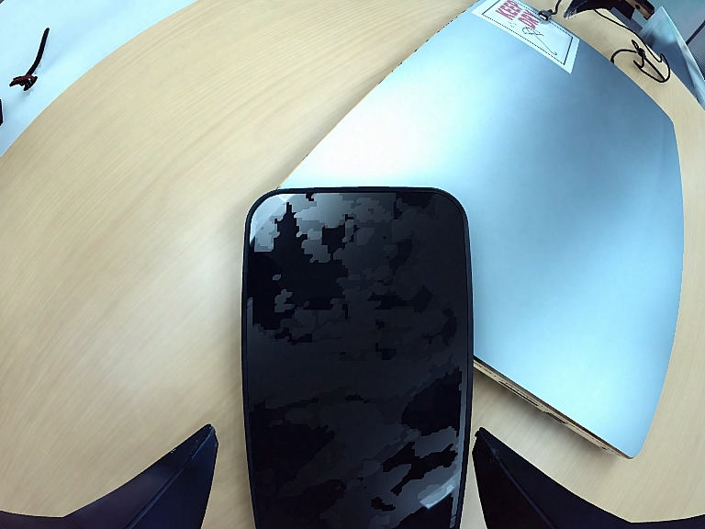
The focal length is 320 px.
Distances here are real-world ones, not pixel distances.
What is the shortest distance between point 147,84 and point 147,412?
0.204m

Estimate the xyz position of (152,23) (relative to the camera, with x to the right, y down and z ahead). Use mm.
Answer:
(-186, -224, 202)

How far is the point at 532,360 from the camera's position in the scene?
11.4cm

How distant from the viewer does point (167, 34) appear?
0.185 m

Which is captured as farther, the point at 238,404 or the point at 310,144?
the point at 310,144

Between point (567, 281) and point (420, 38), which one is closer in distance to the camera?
point (567, 281)

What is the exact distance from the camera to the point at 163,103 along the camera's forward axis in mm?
163

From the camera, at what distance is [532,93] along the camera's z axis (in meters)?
0.161

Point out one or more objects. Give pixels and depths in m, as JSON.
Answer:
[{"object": "black cable", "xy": [640, 50], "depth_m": 0.249}, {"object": "black rounded slab", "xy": [361, 351], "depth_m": 0.105}]

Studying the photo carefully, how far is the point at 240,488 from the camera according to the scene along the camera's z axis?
0.362 ft

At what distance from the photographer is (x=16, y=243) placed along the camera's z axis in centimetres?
12.8

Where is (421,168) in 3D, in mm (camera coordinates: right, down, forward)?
(30, -42, 135)

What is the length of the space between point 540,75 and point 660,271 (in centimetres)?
14.9

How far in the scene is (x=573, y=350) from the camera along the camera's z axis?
0.116 meters

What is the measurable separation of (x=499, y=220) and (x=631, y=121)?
18.7 centimetres

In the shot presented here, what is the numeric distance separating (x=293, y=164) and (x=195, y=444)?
0.130 metres

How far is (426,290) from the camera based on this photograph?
0.353 ft

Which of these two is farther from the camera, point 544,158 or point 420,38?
point 420,38
